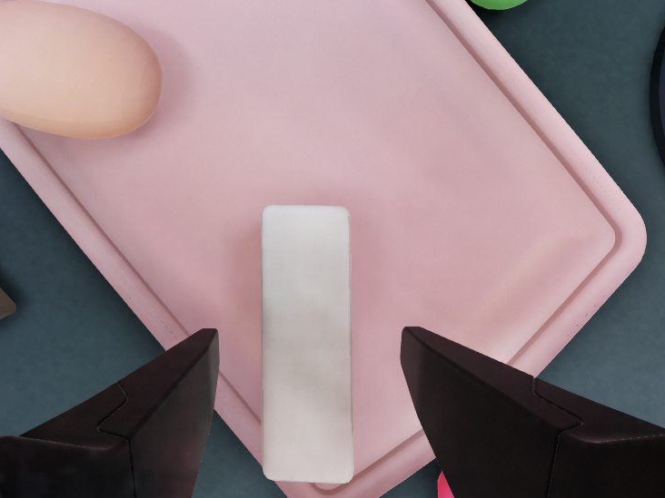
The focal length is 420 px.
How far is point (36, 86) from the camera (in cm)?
11.1
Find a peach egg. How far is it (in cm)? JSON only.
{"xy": [114, 67], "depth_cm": 11.3}
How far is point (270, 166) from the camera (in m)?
0.141
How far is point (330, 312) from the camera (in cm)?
10.7
